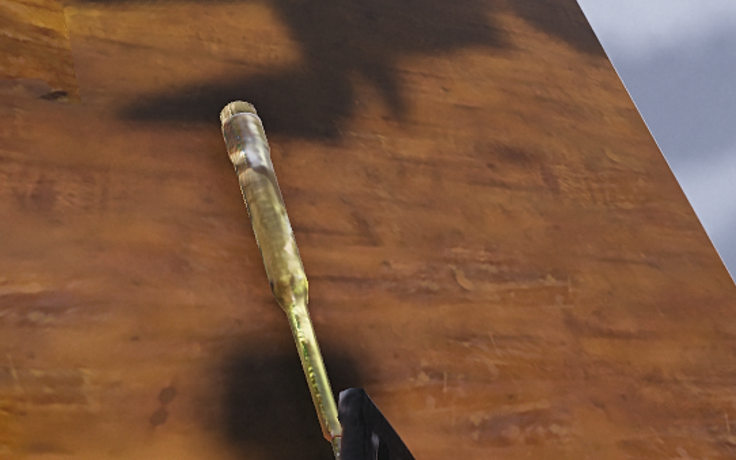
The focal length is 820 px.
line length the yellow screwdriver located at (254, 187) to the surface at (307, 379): 7.0 centimetres
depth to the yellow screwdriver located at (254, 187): 27.5 centimetres
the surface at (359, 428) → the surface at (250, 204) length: 20.1 centimetres
